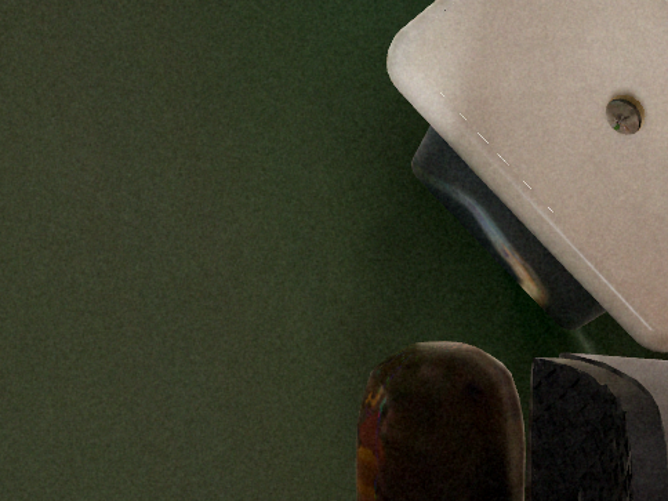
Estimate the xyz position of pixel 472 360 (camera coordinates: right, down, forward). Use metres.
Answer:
(0.014, 0.011, 0.115)

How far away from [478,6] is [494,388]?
4.03 inches

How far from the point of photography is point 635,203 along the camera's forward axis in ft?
0.631

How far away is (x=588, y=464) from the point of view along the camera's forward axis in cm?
9.2

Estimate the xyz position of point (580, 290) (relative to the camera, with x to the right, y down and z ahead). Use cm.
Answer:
(4.8, 0.8, 21.9)

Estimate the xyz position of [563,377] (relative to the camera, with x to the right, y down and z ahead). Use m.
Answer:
(0.019, 0.011, 0.095)

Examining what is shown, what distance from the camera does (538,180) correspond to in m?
0.191

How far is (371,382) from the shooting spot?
0.117m

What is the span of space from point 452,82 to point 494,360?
8.6 cm

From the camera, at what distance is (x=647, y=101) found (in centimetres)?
19.7

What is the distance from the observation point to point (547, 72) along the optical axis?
0.644ft

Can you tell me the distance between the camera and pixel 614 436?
0.283 ft

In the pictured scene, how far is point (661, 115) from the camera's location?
0.197m

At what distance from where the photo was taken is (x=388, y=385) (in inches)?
4.51
